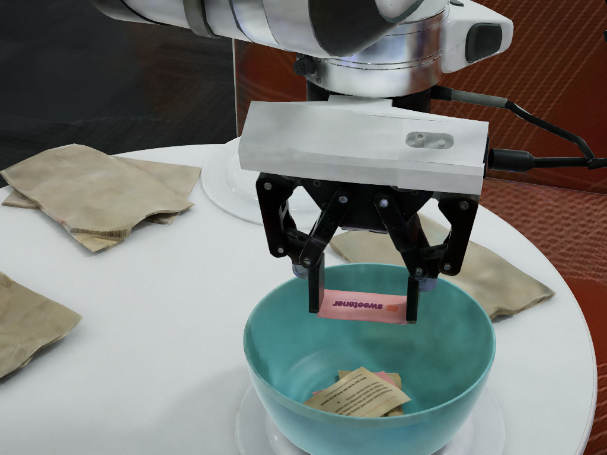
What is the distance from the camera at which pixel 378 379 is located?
85.5 cm

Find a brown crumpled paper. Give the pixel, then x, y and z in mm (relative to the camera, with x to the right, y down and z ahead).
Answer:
[95,217], at (-185, -9, 1069)

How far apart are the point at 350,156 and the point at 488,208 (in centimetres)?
100.0

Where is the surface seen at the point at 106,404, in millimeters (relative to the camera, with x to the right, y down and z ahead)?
(-143, 129, 875)

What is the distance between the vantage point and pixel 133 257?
1.033 meters

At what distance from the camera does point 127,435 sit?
0.847 metres

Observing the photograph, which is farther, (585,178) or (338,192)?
(585,178)

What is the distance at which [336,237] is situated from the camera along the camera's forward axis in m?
1.038

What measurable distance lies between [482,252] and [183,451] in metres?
0.329

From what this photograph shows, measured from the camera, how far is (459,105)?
5.508 feet

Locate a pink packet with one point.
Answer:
[386, 305]

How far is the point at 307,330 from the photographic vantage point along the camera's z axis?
88.5 centimetres

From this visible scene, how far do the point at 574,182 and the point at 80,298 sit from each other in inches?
35.46

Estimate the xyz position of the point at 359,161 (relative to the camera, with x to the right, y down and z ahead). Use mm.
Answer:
(30, -35, 638)

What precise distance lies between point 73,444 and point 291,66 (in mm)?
987

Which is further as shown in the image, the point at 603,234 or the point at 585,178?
the point at 585,178

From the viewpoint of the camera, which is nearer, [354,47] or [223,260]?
[354,47]

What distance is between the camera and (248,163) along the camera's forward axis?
0.654 m

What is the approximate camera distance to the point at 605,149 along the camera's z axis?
64.50 inches
